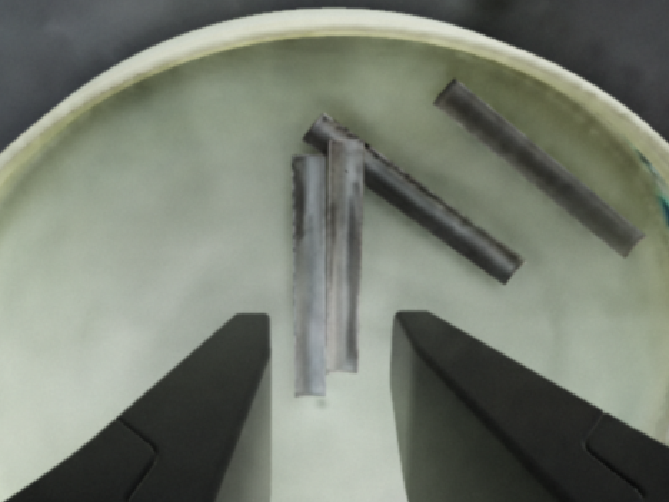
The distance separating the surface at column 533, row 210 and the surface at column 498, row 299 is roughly 0.5 in.
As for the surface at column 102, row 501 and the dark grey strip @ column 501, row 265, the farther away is the dark grey strip @ column 501, row 265.
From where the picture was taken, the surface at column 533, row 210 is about 4.6 in away.
